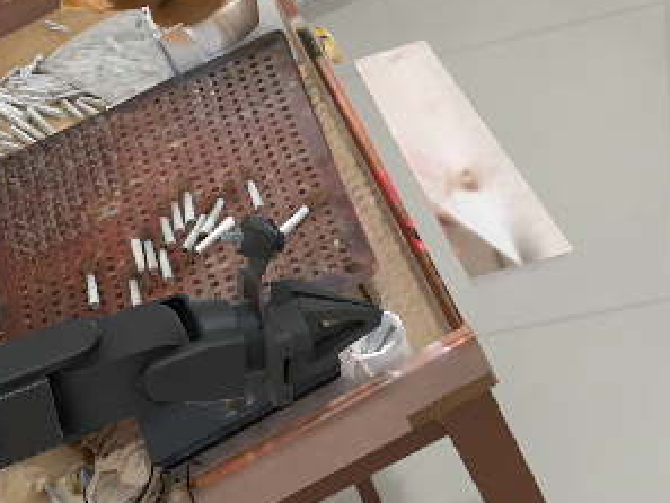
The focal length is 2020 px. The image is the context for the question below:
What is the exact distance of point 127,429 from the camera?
1.720 meters

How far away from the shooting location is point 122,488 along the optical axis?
1.674 metres

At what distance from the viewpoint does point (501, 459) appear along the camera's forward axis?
1691 mm

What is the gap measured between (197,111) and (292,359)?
0.431 metres

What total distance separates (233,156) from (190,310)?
33.8 cm

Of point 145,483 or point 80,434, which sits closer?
point 80,434

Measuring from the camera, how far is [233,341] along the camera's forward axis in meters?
1.498

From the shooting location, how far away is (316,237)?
1.710 m

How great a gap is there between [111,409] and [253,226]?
0.174m

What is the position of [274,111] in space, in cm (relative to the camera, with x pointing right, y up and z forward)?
(-5.6, 12.9, 186.1)

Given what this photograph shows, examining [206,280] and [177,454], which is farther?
[206,280]

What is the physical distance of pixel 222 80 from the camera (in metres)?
1.924

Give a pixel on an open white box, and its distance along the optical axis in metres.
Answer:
(188, 10), 1.929 metres

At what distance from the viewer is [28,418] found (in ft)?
4.845

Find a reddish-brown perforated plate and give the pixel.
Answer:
(210, 113)

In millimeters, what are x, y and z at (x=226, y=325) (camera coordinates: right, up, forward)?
(-81, -56, 1510)

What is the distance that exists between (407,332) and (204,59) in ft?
1.390

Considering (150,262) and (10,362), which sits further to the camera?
(150,262)

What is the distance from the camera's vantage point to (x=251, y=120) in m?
1.864
